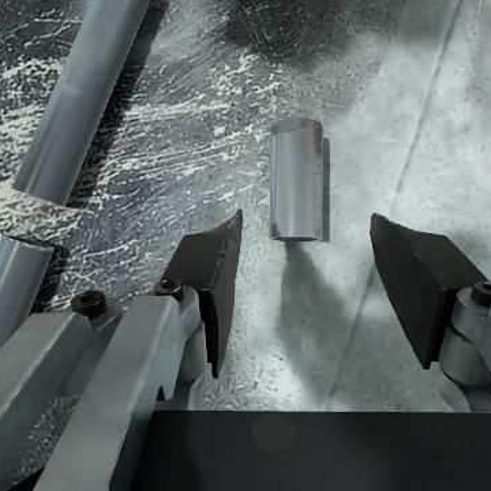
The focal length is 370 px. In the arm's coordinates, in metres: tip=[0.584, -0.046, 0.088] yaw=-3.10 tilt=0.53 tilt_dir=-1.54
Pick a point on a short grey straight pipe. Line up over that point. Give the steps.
Short grey straight pipe: at (292, 141)
Going straight down, the gripper lands at: (299, 229)
Error right in the image ≈ -0.003 m
Error up in the image ≈ 0.039 m
Image right, in the arm's axes = (cos(yaw), sin(yaw)) = (cos(-3.10), sin(-3.10)) = (-0.999, -0.042)
Image up, in the arm's axes = (-sin(yaw), cos(yaw)) = (0.042, -0.999)
Move = error right × image right + error up × image up = -0.003 × (-0.999, -0.042) + 0.039 × (0.042, -0.999) = (0.005, -0.039) m
Target = tip + move = (0.584, -0.046) + (0.005, -0.039) = (0.589, -0.085) m
Length of the move = √(0.005² + (-0.039)²) = 0.039 m
Already lined up (within 0.02 m)? 0.039 ≥ 0.02, so no
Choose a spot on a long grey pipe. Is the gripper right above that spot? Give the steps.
Long grey pipe: at (62, 168)
Going straight down, the gripper lands at: (299, 229)
Error right in the image ≈ -0.107 m
Error up in the image ≈ 0.027 m
Image right, in the arm's axes = (cos(yaw), sin(yaw)) = (cos(-3.10), sin(-3.10)) = (-0.999, -0.042)
Image up, in the arm's axes = (-sin(yaw), cos(yaw)) = (0.042, -0.999)
Move = error right × image right + error up × image up = -0.107 × (-0.999, -0.042) + 0.027 × (0.042, -0.999) = (0.108, -0.022) m
Target = tip + move = (0.584, -0.046) + (0.108, -0.022) = (0.692, -0.068) m
Length of the move = √(0.108² + (-0.022)²) = 0.110 m
Lined up (within 0.02 m)? 0.110 ≥ 0.02, so no
